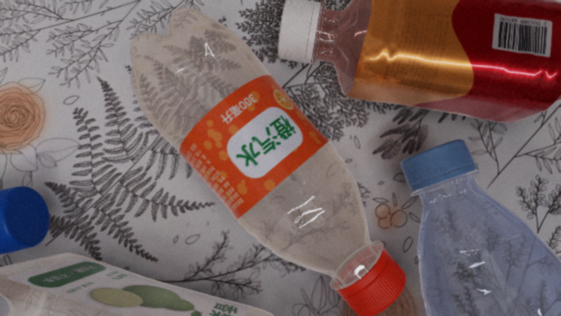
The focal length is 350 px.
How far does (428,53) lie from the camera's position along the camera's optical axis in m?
0.15

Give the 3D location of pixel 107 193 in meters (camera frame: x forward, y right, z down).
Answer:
(0.198, -0.099, 0.020)

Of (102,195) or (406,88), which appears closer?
(406,88)

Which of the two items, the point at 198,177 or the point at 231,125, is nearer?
the point at 231,125

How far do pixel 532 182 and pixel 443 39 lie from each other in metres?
0.10

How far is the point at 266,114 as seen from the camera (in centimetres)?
14.5

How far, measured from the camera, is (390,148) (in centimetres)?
19.9

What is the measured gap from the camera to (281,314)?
18.8cm

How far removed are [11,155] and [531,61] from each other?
272mm

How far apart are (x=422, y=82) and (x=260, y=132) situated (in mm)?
78

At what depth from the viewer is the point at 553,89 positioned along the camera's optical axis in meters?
0.15

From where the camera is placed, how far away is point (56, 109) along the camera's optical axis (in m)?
0.20

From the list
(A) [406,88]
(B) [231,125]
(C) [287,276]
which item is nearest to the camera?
(B) [231,125]

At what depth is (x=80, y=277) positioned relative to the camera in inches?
6.14

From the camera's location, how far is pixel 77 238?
19.5 centimetres

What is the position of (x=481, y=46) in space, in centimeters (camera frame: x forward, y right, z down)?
(15.0, 8.7, -4.8)

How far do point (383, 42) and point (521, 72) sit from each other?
6.0 centimetres
